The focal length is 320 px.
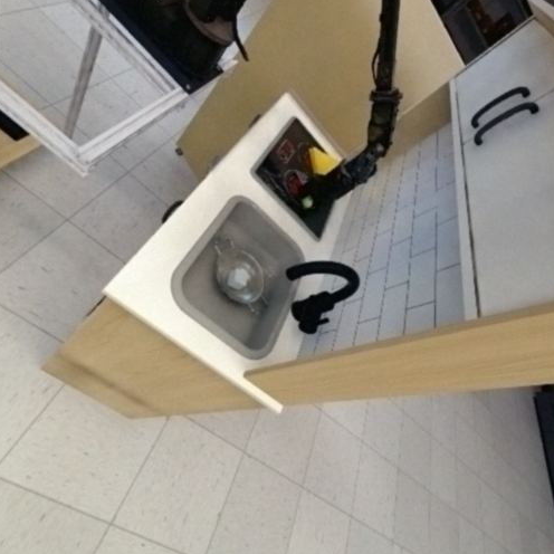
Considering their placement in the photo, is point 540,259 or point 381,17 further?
point 381,17

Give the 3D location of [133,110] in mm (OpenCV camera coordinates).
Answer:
(-584, -680, 1305)

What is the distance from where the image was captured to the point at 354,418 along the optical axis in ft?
5.030

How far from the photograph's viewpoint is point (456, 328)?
235 mm

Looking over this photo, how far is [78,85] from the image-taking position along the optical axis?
2.793 ft

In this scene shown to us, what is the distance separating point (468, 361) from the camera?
251 millimetres

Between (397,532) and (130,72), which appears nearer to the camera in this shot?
(130,72)

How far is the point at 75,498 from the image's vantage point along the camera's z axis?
788mm

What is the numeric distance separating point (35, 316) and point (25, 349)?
0.286ft

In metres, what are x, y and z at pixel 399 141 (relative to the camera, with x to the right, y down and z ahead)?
(0.279, -0.309, 0.725)

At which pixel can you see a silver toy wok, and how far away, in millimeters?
(255, 268), 571 millimeters

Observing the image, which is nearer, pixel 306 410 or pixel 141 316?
pixel 141 316

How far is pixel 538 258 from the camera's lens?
22.9cm

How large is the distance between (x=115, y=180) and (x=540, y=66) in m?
1.181

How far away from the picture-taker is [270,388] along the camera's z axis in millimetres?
421

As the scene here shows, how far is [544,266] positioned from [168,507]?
3.545 ft

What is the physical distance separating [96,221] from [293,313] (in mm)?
852

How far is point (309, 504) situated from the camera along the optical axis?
1.212 metres
